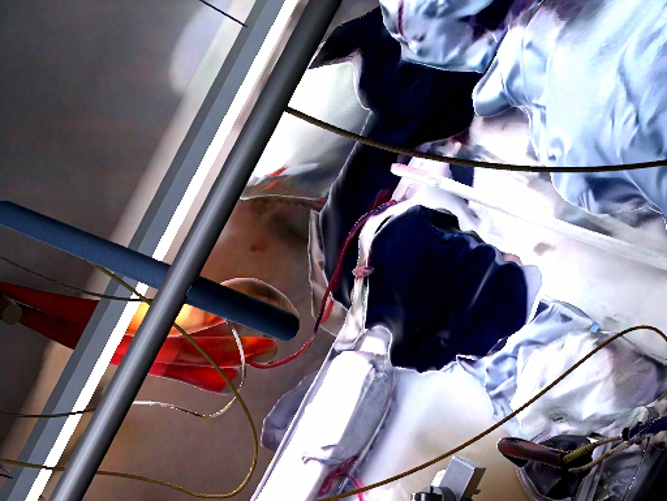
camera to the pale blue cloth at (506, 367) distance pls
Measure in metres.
4.19 m.

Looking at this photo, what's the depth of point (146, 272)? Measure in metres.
3.00 m.

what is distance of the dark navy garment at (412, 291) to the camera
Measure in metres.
4.34 m.

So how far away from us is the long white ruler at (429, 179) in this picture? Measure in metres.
4.41 m.

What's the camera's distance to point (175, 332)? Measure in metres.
4.23 m.

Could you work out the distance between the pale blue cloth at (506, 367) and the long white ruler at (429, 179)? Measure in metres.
0.43 m.

